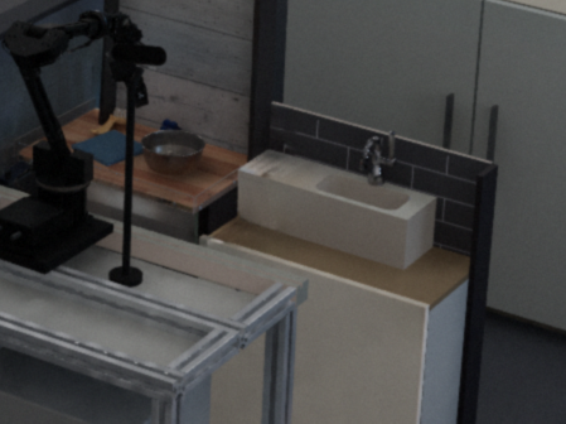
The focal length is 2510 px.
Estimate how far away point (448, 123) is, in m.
5.05
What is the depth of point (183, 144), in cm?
465.4
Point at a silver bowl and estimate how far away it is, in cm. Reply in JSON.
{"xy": [170, 147], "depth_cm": 465.8}
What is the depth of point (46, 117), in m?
4.23
